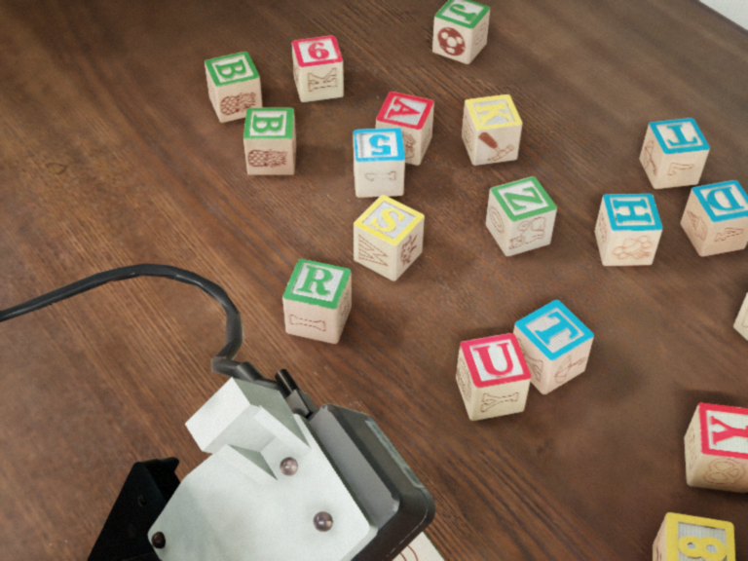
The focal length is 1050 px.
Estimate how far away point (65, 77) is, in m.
0.725
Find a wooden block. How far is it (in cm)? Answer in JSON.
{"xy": [390, 231], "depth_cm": 58.9}
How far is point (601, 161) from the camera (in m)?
0.673
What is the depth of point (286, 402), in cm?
31.6
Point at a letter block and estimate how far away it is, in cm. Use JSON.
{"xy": [723, 211], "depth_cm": 60.2}
